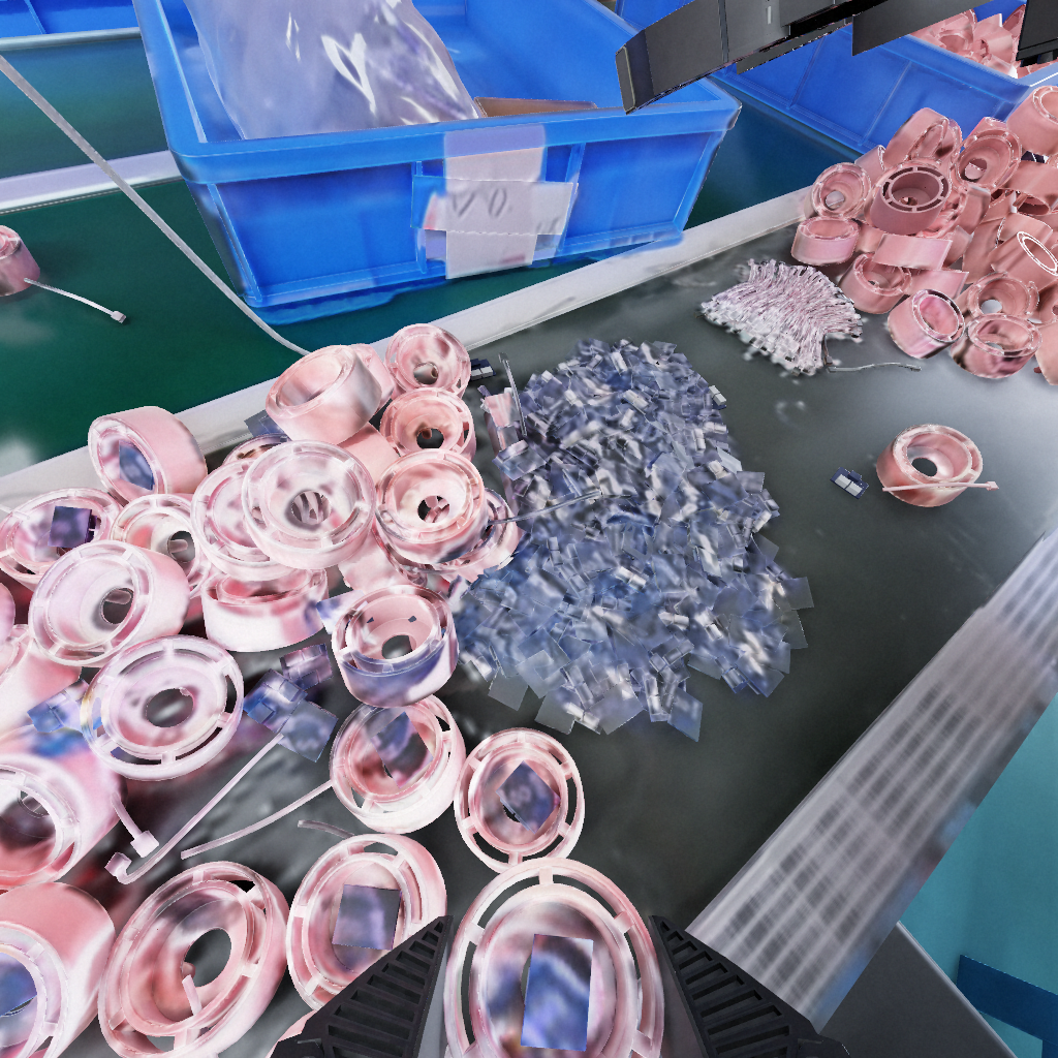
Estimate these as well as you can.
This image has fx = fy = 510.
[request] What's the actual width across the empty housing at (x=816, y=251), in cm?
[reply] About 5.5cm
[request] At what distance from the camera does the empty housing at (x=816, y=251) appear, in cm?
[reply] About 49.7cm
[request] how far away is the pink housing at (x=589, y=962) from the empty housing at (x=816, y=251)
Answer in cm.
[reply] About 59.0cm
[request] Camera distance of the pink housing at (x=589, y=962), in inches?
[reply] About 5.3in
